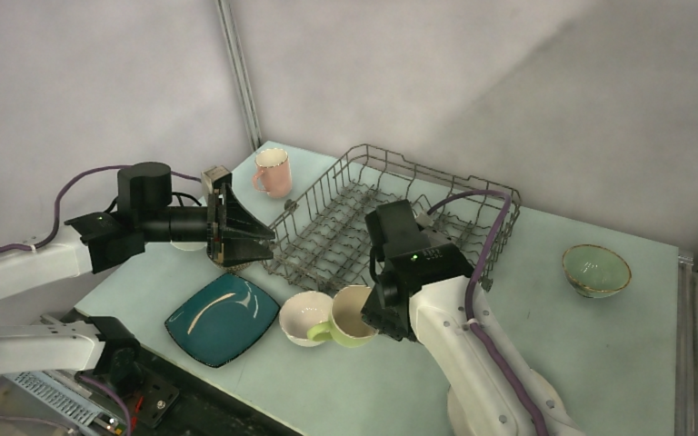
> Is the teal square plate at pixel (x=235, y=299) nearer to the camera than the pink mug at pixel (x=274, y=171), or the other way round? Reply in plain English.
The teal square plate is nearer the lens.
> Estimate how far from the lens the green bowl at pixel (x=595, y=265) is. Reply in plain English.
36.7 inches from the camera.
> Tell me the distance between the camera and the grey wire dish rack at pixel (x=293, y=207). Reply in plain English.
41.1 inches.
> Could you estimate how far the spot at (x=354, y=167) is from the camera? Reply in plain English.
Close to 50.7 inches.
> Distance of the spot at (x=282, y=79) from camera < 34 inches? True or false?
False
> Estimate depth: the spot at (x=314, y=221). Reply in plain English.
Looks like 43.7 inches.
